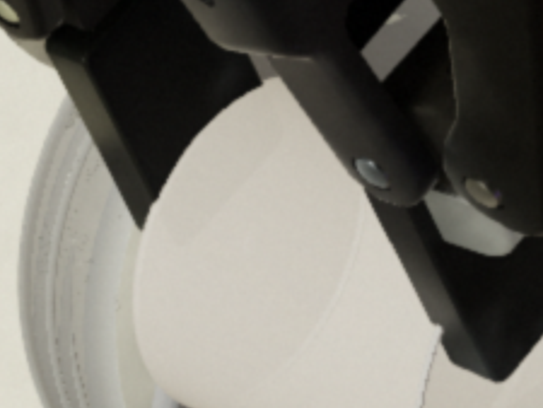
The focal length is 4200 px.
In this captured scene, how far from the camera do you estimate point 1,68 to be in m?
0.630

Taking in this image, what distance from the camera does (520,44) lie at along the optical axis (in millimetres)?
407

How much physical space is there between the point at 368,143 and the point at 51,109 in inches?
7.04

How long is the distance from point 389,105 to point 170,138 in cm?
6.6

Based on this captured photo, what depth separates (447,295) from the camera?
1.556 ft

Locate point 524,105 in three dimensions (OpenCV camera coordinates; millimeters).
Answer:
(25, -10, 417)

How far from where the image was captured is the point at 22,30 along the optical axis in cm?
48.9

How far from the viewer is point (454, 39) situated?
1.364 feet

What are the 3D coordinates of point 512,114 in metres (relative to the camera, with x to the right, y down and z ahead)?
(0.024, -0.009, 0.421)

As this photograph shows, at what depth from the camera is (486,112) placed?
1.391ft

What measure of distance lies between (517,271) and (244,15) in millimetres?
62

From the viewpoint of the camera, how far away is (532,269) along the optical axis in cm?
48.4

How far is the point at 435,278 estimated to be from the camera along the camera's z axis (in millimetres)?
473

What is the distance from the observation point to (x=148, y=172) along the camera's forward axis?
1.666 ft

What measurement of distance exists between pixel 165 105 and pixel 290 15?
0.231ft

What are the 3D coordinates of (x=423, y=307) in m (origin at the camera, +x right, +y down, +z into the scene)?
(0.017, 0.012, 0.482)
